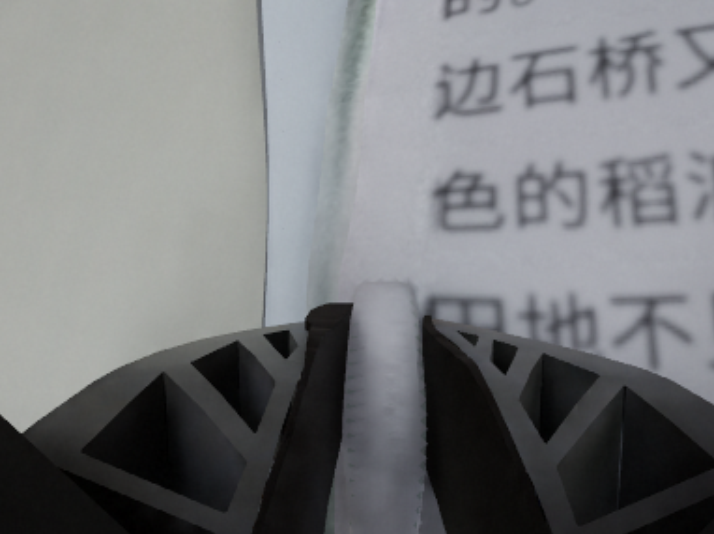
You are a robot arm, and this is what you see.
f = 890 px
Q1. The surface at (430,454) is less than 5 centimeters from camera, true?
A1. no

Q2. Which has the lower depth value, the surface at (638,447) or the surface at (419,146)? Use a full sentence.
A2. Of the surface at (638,447) and the surface at (419,146), the shallower in depth is the surface at (638,447).

Q3. How far does the surface at (352,14) lie from the point of view of this shot? Report lengths in cm. Use a full sentence.
A3. The distance between the camera and the surface at (352,14) comes out to 16.0 centimeters.

Q4. So how far away from us is the surface at (608,480) in this picture? Report lengths in cm. Use a full sentence.
A4. The surface at (608,480) appears at a camera distance of 7.9 centimeters.

Q5. Need depth of the surface at (688,62) from the camera. Report lengths in cm. Use a full sentence.
A5. From where the picture was taken, the surface at (688,62) is about 12.7 centimeters away.

Q6. What depth does the camera see the surface at (600,196) at? Report lengths in cm. Use a full sentence.
A6. Relative to the camera, the surface at (600,196) sits at a depth of 12.7 centimeters.

